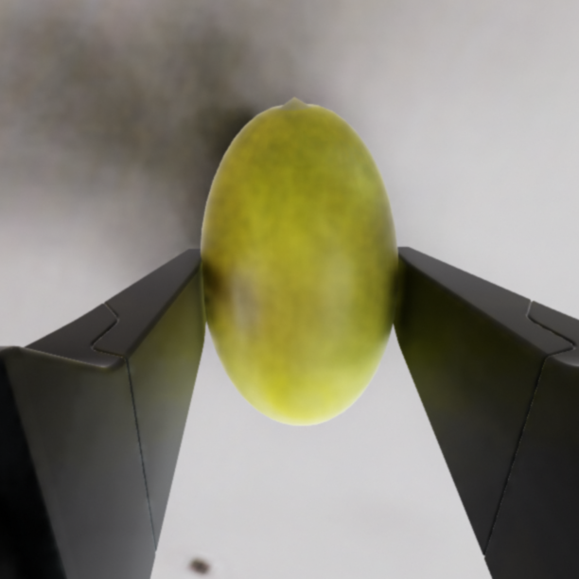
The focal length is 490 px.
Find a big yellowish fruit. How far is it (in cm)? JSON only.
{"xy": [274, 305], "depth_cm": 8.6}
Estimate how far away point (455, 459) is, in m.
0.079
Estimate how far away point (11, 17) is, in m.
0.112
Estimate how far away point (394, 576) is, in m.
0.198
